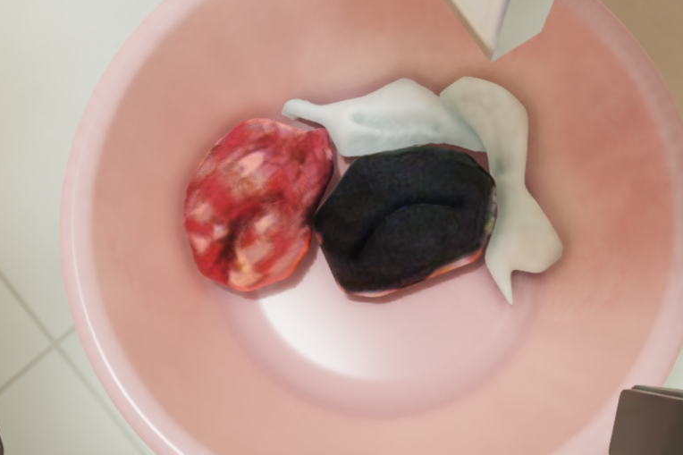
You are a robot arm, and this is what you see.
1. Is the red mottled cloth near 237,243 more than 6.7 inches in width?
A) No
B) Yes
A) No
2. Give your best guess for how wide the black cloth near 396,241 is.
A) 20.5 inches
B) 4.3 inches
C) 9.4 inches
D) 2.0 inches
B) 4.3 inches
